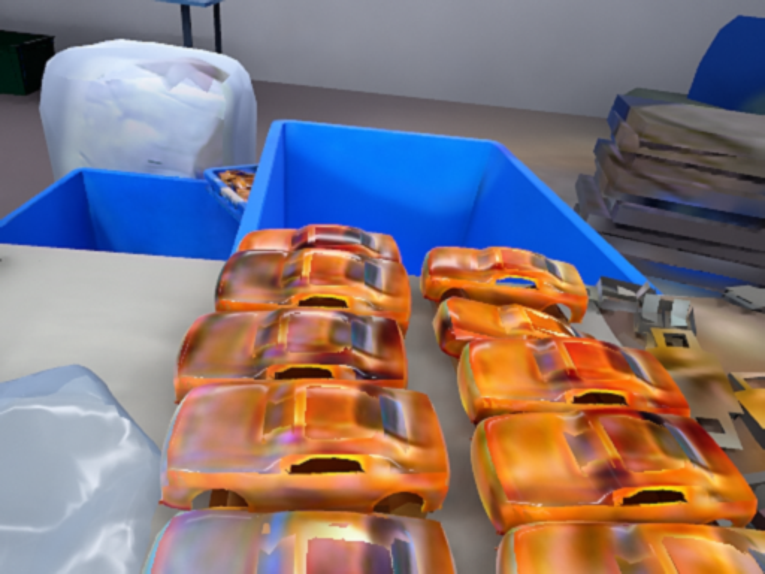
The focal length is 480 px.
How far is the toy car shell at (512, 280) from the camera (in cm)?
35.2
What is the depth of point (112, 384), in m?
0.281
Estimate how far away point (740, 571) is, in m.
0.175
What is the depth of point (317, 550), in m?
0.184
